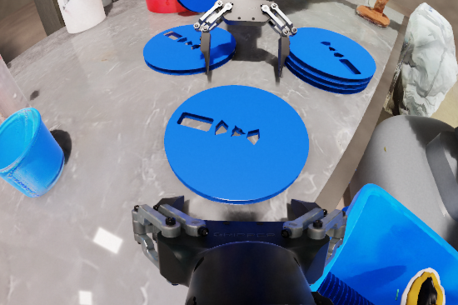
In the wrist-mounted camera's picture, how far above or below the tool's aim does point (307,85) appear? Up by 140 mm
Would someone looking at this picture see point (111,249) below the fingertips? Yes
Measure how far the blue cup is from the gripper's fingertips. ~315 mm
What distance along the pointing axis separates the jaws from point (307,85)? ~140 mm
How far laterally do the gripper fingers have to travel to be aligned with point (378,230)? Right by 241 mm
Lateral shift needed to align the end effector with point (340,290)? Right by 216 mm
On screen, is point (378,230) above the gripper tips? No
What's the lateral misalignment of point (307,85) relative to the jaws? Right by 119 mm
